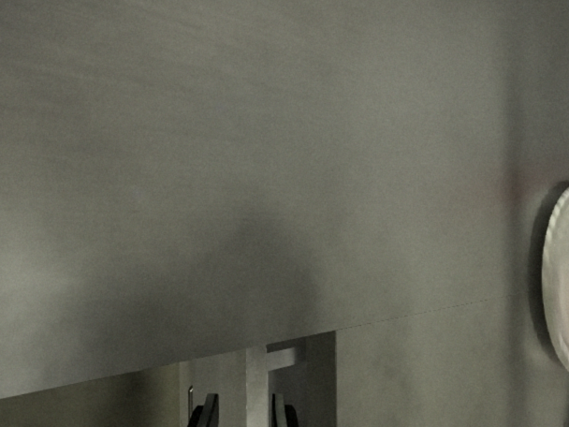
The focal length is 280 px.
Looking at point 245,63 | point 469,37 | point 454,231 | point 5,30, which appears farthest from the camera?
point 469,37

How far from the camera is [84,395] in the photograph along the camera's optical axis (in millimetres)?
799

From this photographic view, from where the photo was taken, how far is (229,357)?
226mm

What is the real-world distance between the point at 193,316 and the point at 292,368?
30.2cm

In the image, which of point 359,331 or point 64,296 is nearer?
point 64,296

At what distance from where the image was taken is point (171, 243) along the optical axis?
0.454 feet

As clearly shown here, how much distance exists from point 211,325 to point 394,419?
17.2 cm

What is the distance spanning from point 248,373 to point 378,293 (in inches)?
4.48

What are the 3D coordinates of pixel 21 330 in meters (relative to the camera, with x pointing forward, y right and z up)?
(0.104, -0.112, -0.049)

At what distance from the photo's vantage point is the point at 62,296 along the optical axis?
112mm

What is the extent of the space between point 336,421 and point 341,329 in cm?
6.3

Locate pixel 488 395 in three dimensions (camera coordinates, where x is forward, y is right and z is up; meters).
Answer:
(0.278, 0.196, -0.180)

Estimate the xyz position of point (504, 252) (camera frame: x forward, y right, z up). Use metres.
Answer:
(0.308, 0.225, -0.043)

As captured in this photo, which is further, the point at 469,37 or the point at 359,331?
the point at 469,37

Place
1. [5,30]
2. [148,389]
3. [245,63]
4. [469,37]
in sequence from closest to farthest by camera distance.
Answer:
[5,30] < [245,63] < [469,37] < [148,389]

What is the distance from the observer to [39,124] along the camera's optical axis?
0.11 meters

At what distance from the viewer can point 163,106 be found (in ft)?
0.47

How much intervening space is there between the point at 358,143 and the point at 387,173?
35mm

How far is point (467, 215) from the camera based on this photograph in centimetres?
27.7

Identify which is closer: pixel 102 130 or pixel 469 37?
pixel 102 130

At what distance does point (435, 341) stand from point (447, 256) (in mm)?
74

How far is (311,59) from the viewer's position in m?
0.20

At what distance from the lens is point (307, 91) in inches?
7.53
